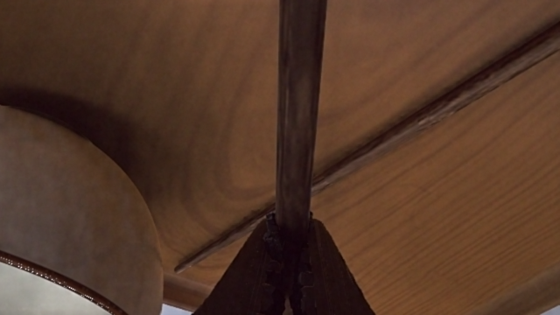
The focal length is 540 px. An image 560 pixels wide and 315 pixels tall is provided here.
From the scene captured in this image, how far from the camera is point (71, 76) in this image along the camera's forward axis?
0.551 ft

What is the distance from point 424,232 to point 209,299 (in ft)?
0.531

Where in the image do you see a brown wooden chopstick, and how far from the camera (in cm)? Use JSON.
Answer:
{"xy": [421, 117], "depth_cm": 16.4}

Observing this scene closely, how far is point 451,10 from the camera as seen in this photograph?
0.142 metres

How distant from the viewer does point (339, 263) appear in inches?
3.09

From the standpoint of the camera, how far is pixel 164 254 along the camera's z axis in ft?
0.785

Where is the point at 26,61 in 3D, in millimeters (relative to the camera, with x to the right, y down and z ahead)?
(-78, -29, 165)

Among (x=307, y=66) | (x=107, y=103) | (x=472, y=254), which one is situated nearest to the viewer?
(x=307, y=66)

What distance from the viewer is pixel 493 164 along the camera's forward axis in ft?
0.602

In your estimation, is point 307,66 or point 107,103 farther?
point 107,103

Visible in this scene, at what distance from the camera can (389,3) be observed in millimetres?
142

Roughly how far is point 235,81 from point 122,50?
3.5 cm

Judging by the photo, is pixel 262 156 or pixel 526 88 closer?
pixel 526 88

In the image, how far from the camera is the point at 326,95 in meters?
0.167

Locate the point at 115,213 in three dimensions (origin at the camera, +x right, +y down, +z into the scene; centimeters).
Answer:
(-4.5, 1.5, 14.6)

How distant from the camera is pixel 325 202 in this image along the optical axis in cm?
20.5

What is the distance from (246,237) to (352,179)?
0.057 metres

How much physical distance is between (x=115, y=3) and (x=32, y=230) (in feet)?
0.213
